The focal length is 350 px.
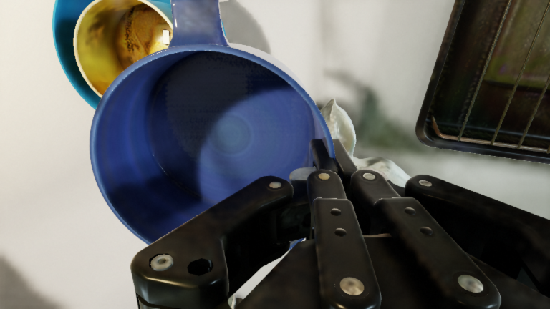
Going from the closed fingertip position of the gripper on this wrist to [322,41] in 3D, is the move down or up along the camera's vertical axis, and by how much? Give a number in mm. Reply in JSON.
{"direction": "up", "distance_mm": 87}

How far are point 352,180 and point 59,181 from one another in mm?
310

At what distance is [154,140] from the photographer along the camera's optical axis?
0.649 feet

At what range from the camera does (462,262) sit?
0.078 m

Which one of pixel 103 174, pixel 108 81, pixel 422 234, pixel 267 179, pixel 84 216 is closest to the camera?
pixel 422 234

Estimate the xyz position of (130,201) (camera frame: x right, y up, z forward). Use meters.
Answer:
(-0.072, -0.023, 0.174)

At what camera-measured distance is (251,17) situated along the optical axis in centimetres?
26.0

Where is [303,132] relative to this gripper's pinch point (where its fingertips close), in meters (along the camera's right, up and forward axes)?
(-0.008, 0.013, 0.020)

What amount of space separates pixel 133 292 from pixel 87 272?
0.172 ft

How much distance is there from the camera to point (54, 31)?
0.230 meters

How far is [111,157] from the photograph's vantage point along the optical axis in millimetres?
165

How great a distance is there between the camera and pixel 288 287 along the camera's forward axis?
0.260 ft

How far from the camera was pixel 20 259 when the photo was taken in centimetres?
37.1

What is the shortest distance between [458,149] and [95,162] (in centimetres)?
24.5

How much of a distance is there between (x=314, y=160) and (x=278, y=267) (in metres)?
0.068

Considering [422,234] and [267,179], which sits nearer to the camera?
[422,234]

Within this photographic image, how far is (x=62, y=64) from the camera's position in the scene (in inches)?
9.40

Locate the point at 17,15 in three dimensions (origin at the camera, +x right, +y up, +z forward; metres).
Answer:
(-0.199, 0.108, 0.269)

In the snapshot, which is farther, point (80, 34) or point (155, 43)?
point (155, 43)

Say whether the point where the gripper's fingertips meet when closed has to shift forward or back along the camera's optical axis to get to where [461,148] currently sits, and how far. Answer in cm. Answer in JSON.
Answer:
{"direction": "forward", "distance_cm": 9.2}

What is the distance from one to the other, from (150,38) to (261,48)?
0.268 ft

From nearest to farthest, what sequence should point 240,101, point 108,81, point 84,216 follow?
1. point 240,101
2. point 108,81
3. point 84,216

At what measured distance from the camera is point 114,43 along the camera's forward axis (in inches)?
10.10

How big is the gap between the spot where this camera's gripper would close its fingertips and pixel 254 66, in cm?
5.8

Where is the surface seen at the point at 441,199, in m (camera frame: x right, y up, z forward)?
(0.054, -0.015, 0.114)

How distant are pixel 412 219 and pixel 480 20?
8.81 inches

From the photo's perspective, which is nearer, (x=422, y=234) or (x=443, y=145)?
(x=422, y=234)
